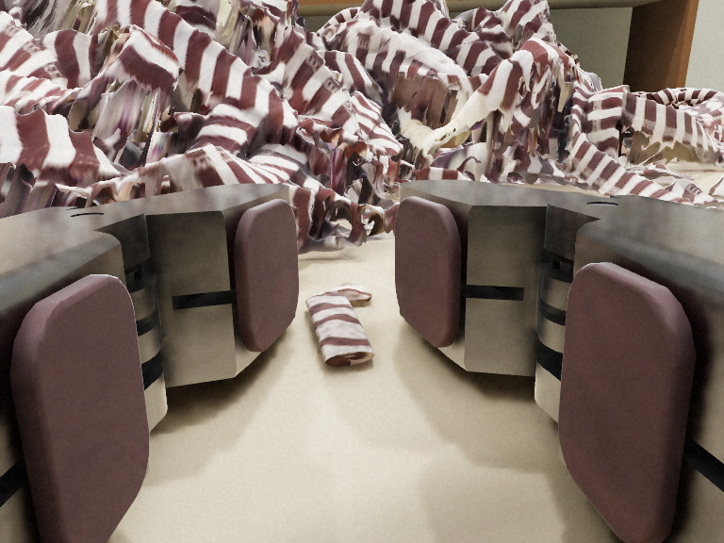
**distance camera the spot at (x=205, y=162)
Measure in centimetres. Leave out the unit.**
15.7

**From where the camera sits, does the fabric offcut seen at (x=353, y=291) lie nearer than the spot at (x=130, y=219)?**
no

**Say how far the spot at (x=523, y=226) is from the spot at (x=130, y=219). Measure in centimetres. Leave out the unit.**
6.7

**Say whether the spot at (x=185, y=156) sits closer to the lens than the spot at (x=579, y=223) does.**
no

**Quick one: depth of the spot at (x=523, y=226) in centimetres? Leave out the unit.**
10.4

